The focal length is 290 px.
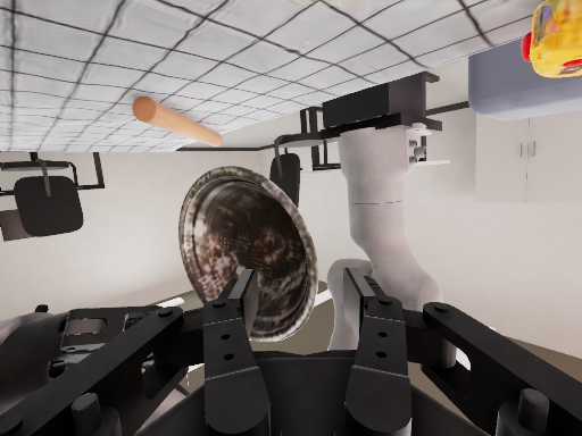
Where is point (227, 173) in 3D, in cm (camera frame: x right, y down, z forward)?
(-4.3, -3.1, 19.6)

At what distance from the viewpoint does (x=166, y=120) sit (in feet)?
0.99

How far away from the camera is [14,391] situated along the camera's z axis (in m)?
0.21

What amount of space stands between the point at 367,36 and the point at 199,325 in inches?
7.89

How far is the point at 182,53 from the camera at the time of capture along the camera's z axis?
196 mm

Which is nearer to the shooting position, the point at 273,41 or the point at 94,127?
the point at 273,41

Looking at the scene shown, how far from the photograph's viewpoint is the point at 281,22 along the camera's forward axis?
6.50 inches

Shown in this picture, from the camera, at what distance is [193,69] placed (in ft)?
0.73

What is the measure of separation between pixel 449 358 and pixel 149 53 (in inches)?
9.34

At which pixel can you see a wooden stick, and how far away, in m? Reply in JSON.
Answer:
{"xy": [144, 112], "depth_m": 0.277}

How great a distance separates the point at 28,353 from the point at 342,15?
1.031 feet

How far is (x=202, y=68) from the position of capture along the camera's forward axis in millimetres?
223

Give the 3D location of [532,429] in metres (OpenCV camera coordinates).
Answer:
(0.053, 0.047, 0.063)

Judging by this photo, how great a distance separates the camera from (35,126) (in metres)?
0.36

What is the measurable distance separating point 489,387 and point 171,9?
203 millimetres

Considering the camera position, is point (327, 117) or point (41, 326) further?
point (327, 117)

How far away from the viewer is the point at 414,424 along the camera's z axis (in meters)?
0.06
